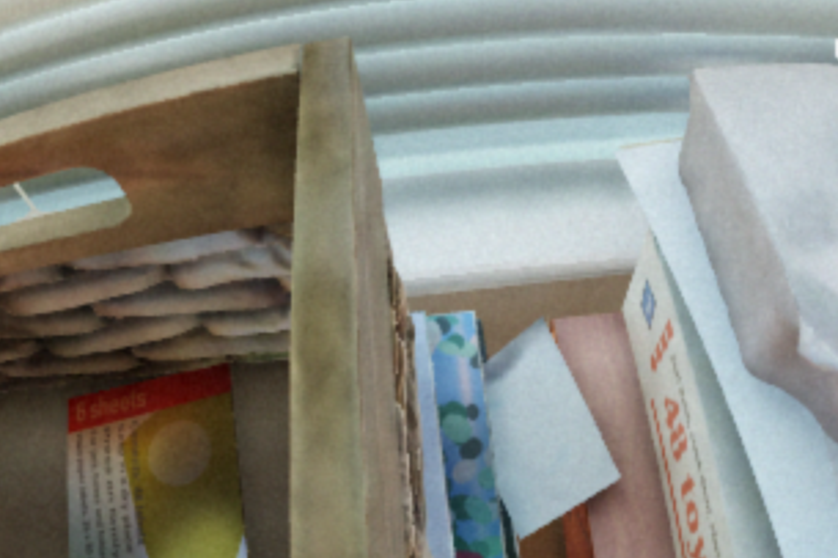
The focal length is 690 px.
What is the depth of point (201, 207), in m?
0.156
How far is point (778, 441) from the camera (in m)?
0.147
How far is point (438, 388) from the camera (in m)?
0.223
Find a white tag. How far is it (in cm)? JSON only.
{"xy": [567, 465], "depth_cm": 21.0}
